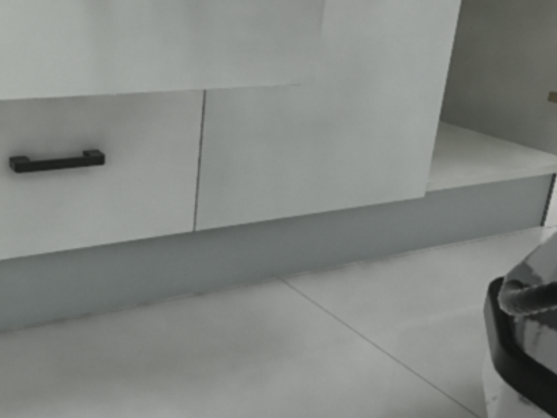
Q1. Give the depth of point [315, 415] relative to the camera. Reply in plain English.
A1. I'd estimate 76 cm.

Q2. Give the depth of point [515, 285] relative to the camera. Reply in plain English.
A2. I'd estimate 68 cm.

Q3. Give the depth of point [325, 391] relative to the camera. Reply in plain English.
A3. I'd estimate 81 cm.

